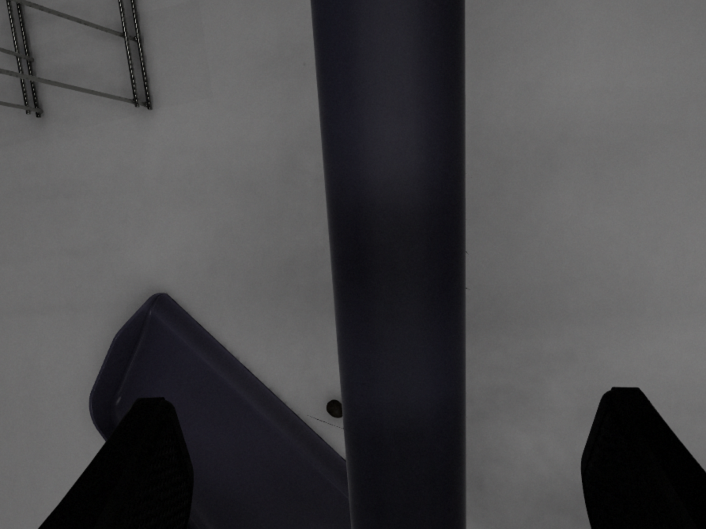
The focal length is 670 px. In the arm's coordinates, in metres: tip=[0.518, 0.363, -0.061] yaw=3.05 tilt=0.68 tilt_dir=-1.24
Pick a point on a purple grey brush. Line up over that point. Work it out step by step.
Purple grey brush: at (386, 34)
Where the gripper would land: (420, 399)
Error right in the picture ≈ -0.003 m
Error up in the picture ≈ 0.067 m
Picture right, in the arm's axes = (cos(yaw), sin(yaw)) = (cos(3.05), sin(3.05)) = (-0.996, 0.091)
Picture up, in the arm's axes = (-sin(yaw), cos(yaw)) = (-0.091, -0.996)
Move = error right · picture right + error up · picture up = -0.003 · (-0.996, 0.091) + 0.067 · (-0.091, -0.996) = (-0.003, -0.067) m
Goal = tip + move = (0.518, 0.363) + (-0.003, -0.067) = (0.515, 0.296) m
Length of the move = √((-0.003)² + (-0.067)²) = 0.067 m
Lined up before moving (within 0.02 m)? 0.067 ≥ 0.02, so no
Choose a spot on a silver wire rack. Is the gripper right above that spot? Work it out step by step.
Silver wire rack: at (131, 69)
Where the gripper would land: (420, 399)
Error right in the picture ≈ -0.227 m
Error up in the picture ≈ 0.131 m
Picture right, in the arm's axes = (cos(yaw), sin(yaw)) = (cos(3.05), sin(3.05)) = (-0.996, 0.091)
Picture up, in the arm's axes = (-sin(yaw), cos(yaw)) = (-0.091, -0.996)
Move = error right · picture right + error up · picture up = -0.227 · (-0.996, 0.091) + 0.131 · (-0.091, -0.996) = (0.214, -0.151) m
Goal = tip + move = (0.518, 0.363) + (0.214, -0.151) = (0.732, 0.212) m
Length of the move = √(0.214² + (-0.151)²) = 0.262 m
Lined up (within 0.02 m)? 0.262 ≥ 0.02, so no
